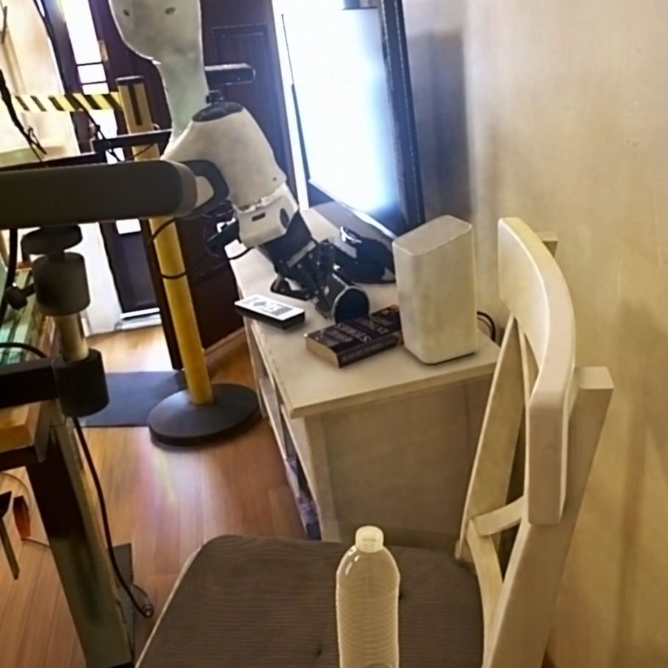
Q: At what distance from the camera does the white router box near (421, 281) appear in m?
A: 1.13m
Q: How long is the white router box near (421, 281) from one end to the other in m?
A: 0.23m
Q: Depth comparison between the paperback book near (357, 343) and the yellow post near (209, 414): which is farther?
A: The yellow post
